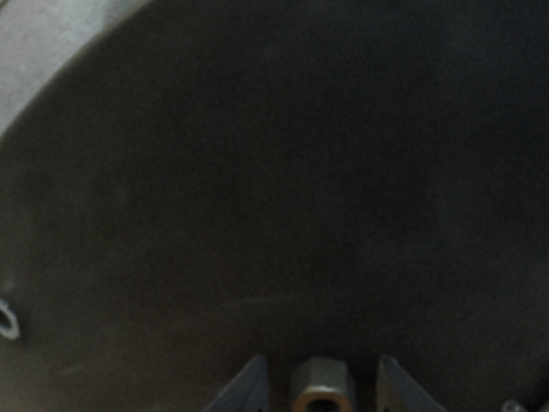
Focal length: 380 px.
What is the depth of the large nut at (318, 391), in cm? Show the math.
Real span ≈ 1.8 cm
Edges: (289, 391), (355, 391)
Span in the image = 355 − 289 = 66 px
Distance = focal length × real span / span in the image = 380 × 1.8 / 66 = 10.4 cm
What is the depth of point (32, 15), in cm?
81.6
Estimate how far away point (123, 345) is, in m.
0.11
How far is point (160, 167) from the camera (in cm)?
8.3
